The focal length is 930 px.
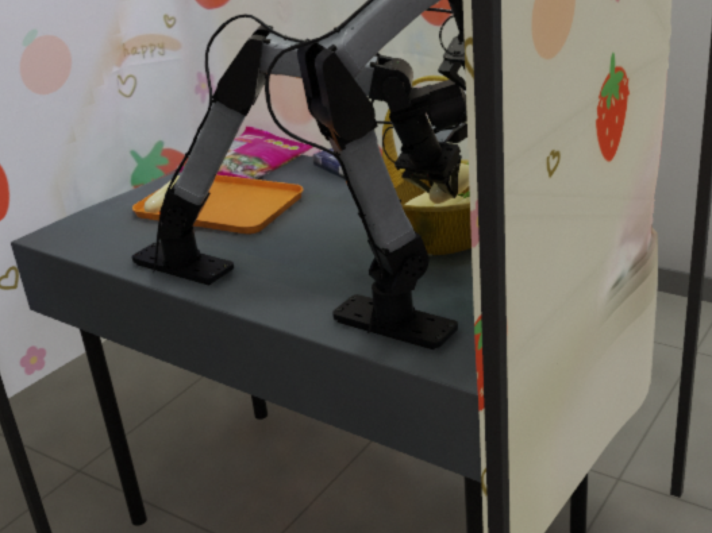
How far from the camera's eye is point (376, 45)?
4.089 feet

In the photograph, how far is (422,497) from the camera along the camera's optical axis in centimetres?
220.1

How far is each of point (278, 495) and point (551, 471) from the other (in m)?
0.924

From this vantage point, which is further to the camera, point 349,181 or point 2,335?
point 2,335

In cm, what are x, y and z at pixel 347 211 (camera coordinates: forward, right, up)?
(188.4, -1.6, 11.2)

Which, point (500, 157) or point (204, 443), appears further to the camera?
point (204, 443)

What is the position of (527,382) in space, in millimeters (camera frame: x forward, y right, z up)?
(1343, 248, -168)

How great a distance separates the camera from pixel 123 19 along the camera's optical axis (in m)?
2.019

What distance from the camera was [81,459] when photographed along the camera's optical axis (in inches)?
96.39

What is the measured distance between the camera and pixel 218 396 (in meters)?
2.640

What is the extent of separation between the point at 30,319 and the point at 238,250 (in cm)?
56.4

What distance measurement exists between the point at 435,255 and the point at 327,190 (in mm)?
390

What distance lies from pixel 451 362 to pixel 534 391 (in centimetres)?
12.9

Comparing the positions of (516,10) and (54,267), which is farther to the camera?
(54,267)

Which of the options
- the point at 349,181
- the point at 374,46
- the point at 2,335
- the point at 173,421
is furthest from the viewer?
the point at 173,421

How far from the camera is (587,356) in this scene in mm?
1525

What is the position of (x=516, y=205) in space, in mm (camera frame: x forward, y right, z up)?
(1185, 205, 78)

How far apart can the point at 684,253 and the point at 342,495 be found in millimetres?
1329

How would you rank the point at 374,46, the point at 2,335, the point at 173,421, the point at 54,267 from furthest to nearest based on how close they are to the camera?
1. the point at 173,421
2. the point at 2,335
3. the point at 54,267
4. the point at 374,46

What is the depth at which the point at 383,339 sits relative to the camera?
4.769 ft

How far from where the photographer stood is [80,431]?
255.7 cm

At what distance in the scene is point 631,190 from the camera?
4.987 ft

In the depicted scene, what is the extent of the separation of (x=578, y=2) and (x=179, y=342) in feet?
3.006
